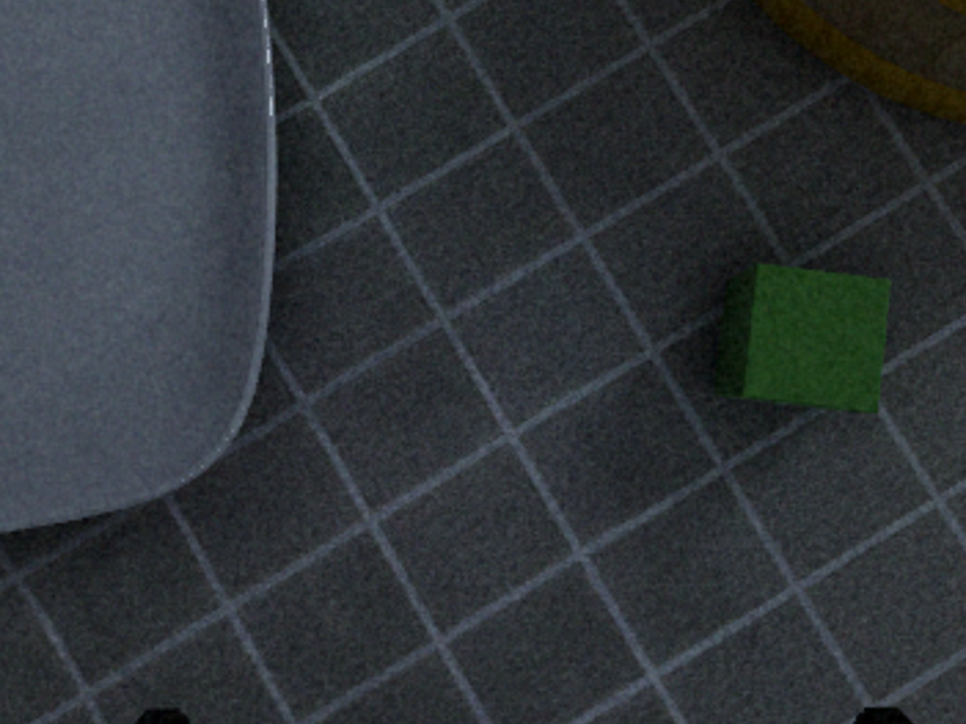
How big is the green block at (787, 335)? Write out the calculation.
Physical span ≈ 4.2 cm
Endpoints: (721, 328), (883, 346)
Span in the image = √((883 − 721)² + (346 − 328)²) = 163 px
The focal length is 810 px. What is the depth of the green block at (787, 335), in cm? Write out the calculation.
Distance = focal length × physical span / span in the image = 810 × 4.2 / 163 = 20.9 cm
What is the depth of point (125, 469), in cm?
21.7
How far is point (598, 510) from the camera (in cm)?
23.3
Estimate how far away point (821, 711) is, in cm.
22.7
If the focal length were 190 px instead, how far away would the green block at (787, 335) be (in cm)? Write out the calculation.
Distance = focal length × physical span / span in the image = 190 × 4.2 / 163 = 4.9 cm
